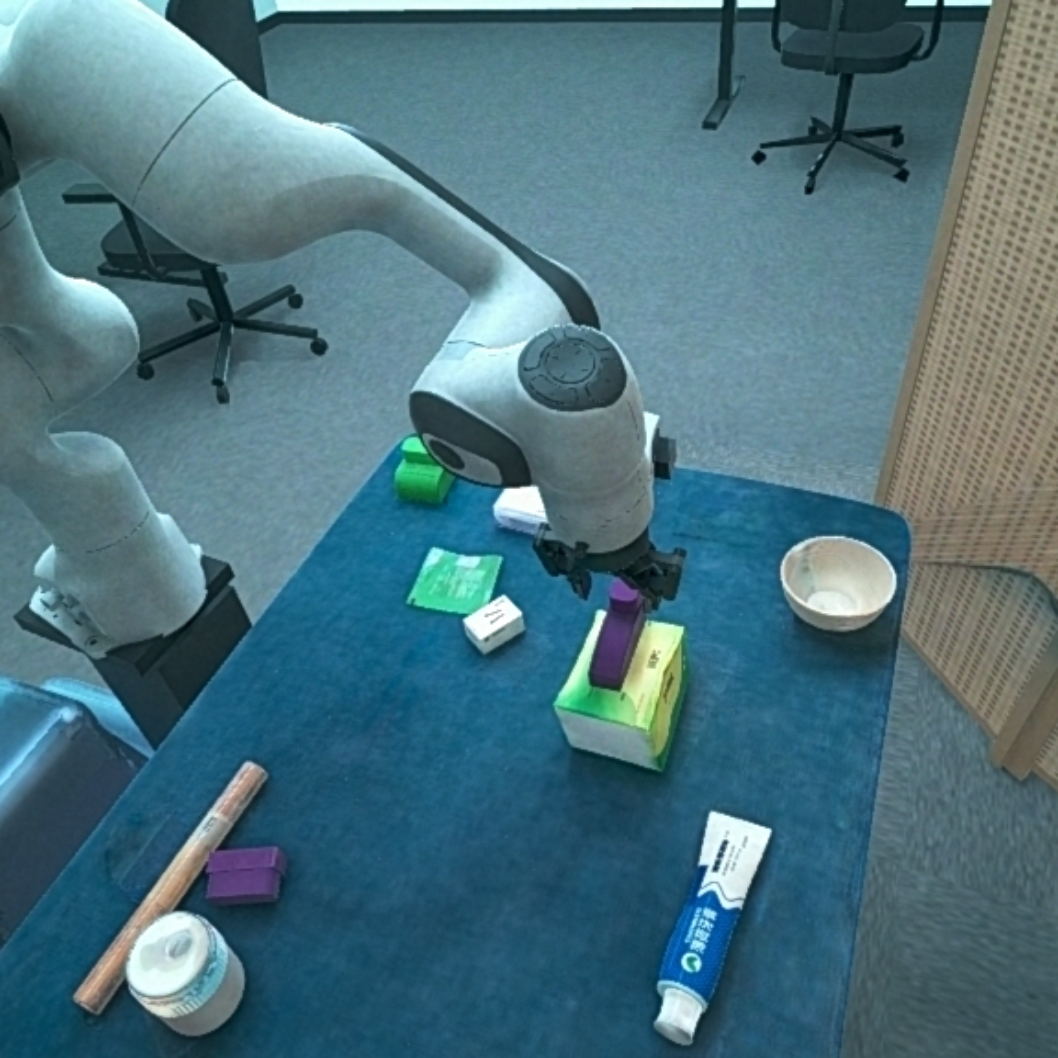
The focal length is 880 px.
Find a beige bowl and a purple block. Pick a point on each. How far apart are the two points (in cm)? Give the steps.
Beige bowl: at (836, 568), depth: about 100.3 cm
Purple block: at (614, 649), depth: about 84.7 cm
Difference in the image plane: about 27.9 cm
Depth difference = 100.3 - 84.7 = 15.6 cm
Straight-line distance = sqrt(difference in the image plane^2 + depth difference^2) = sqrt(27.9^2 + 15.6^2) = 32.0 cm
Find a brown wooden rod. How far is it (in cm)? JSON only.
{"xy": [213, 825], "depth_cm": 84.0}
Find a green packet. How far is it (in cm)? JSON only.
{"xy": [438, 575], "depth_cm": 107.9}
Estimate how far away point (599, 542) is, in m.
0.677
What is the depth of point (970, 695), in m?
1.673
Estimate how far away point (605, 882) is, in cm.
78.9
